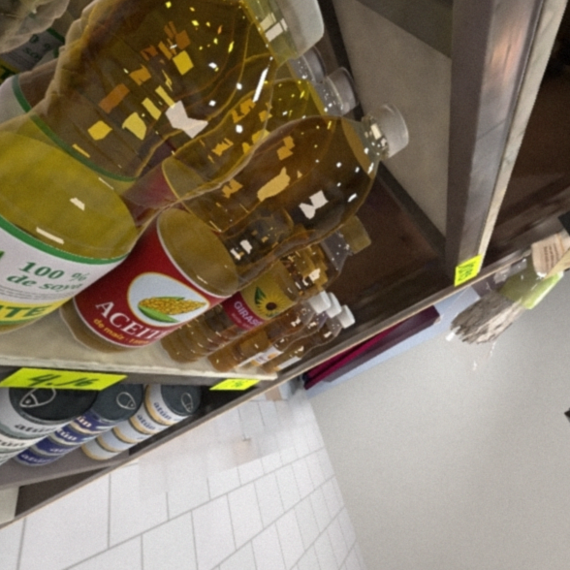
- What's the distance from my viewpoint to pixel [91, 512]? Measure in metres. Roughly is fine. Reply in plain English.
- The camera is 0.86 m from pixel [91, 512].
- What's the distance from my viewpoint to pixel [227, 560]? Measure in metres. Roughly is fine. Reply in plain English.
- The camera is 1.08 m from pixel [227, 560].
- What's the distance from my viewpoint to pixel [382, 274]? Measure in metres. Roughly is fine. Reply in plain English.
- The camera is 0.43 m from pixel [382, 274].
